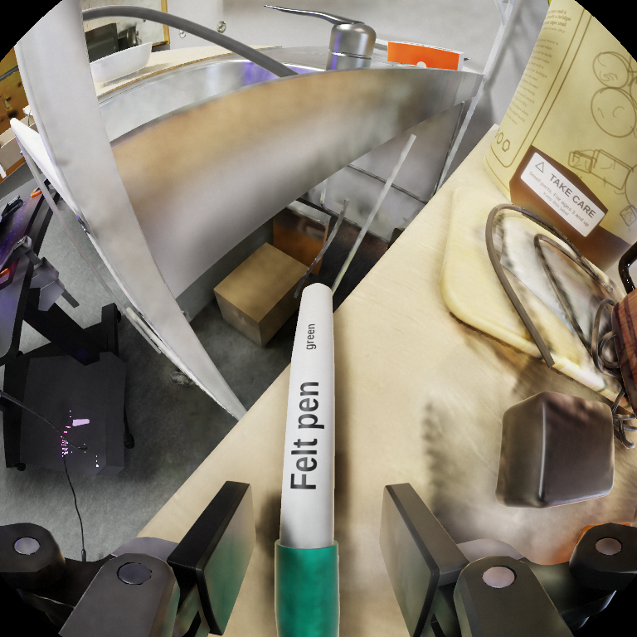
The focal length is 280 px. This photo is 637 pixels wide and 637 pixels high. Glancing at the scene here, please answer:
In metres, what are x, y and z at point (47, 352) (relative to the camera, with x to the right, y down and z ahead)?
(-1.182, 0.147, 0.819)

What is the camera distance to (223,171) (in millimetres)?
116

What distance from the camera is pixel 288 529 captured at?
6.0cm

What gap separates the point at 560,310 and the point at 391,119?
0.799 feet

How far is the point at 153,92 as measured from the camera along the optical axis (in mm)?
351

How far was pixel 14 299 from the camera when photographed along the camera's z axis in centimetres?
25.7

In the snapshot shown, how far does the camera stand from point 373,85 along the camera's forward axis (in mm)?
167

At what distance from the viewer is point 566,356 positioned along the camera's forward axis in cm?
10.1

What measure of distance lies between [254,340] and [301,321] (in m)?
1.010

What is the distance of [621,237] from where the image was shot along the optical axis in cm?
12.1

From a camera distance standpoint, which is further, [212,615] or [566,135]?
[566,135]

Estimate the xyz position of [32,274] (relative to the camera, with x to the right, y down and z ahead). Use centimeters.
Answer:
(-49.3, -7.7, 30.3)

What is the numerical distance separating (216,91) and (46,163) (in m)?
0.598

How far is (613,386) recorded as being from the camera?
95 mm

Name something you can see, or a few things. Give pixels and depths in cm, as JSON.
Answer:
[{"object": "marker", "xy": [299, 463], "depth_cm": 6.9}, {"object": "white bowl", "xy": [119, 69], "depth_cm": 33.4}, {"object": "dark charger", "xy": [554, 454], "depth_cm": 6.1}, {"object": "grey faucet", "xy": [202, 31], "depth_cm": 12.1}]

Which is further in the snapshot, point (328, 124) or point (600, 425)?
point (328, 124)

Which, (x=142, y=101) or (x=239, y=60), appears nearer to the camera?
(x=142, y=101)

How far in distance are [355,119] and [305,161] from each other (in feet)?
0.215
